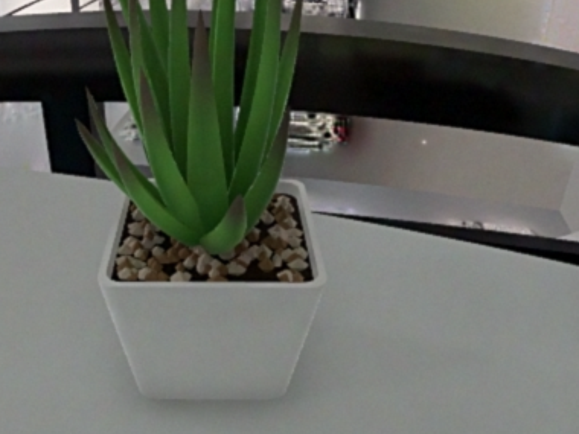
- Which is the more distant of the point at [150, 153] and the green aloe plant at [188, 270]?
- The green aloe plant at [188, 270] is the farther one.
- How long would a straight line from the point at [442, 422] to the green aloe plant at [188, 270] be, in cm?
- 8.0 centimeters
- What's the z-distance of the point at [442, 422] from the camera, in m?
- 0.155 meters, roughly.
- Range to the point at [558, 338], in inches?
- Its depth is about 7.5 inches.
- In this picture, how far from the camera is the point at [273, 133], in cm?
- Close to 14.7 centimeters.
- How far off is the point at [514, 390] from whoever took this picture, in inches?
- Roughly 6.6 inches from the viewpoint.
